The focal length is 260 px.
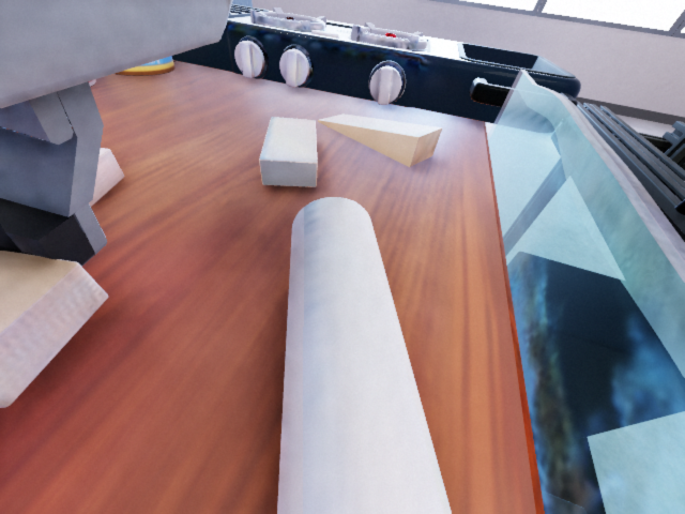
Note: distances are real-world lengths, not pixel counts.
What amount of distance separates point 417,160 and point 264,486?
17.9cm

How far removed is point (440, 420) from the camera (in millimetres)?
71

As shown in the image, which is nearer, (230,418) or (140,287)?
(230,418)

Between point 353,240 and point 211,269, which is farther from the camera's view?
point 211,269

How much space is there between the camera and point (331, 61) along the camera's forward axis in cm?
25.4

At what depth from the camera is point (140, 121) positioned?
0.180m

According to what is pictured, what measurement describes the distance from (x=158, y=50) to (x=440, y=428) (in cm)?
12.0

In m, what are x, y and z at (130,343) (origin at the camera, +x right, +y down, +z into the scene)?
(-0.062, 0.025, 0.077)

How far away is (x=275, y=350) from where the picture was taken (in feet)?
0.261

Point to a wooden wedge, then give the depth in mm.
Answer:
(399, 144), 170 mm

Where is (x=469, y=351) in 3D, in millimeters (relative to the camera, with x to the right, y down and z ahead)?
(42, 31, 86)

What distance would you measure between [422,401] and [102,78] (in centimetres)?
34.6

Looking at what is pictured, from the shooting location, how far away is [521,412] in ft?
0.245

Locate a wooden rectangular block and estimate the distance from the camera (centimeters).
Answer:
(297,149), 14.3 centimeters

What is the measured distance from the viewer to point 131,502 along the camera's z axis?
0.179 feet

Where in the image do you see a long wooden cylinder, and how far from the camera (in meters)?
(326, 466), 0.040 meters

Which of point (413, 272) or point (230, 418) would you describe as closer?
point (230, 418)

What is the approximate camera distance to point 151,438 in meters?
0.062

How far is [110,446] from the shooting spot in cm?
6.0

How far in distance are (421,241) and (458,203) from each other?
0.148 feet
